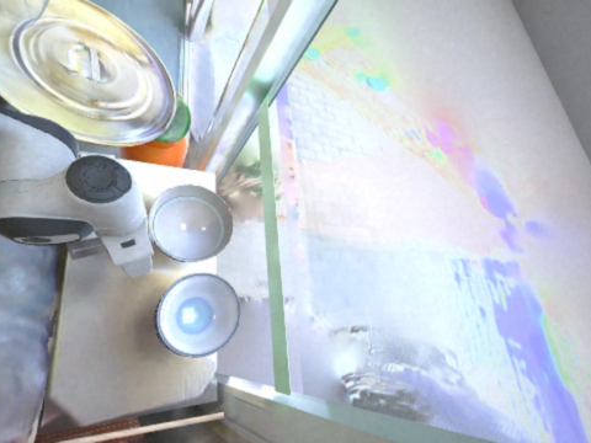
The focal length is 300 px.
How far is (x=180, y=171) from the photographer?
922 millimetres

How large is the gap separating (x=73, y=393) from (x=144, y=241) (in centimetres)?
40.2

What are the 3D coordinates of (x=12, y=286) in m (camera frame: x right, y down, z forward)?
(-0.631, 0.144, 0.679)

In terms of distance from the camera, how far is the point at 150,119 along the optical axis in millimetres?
1031

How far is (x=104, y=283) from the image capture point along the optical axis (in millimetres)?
730

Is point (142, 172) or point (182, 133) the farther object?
point (182, 133)

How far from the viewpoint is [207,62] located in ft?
7.029

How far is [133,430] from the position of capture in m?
0.581

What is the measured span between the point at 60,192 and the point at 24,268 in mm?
482

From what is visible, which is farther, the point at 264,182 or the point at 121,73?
the point at 121,73

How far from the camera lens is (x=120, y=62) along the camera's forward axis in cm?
99.1

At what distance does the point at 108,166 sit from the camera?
1.324ft

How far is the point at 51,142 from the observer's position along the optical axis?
0.422 meters

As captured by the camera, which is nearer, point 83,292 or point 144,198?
point 83,292

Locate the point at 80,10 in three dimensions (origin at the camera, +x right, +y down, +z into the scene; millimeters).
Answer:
(-694, -680, 975)

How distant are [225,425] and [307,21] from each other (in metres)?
0.999

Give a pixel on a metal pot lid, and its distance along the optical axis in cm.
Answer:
[108, 59], 97.1 cm

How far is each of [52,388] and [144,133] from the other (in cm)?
73.6
